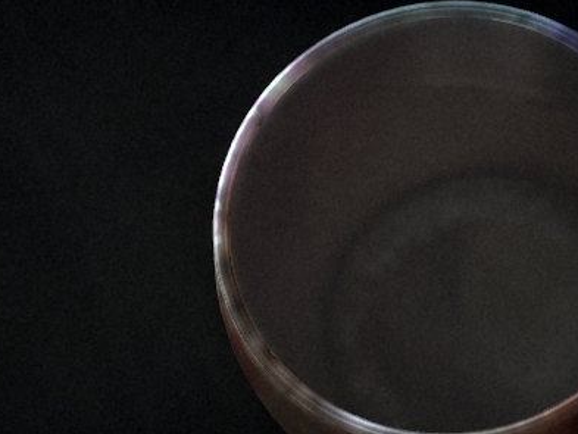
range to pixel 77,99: 62.2 centimeters
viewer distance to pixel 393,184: 59.7 centimeters
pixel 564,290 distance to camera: 59.4 centimeters
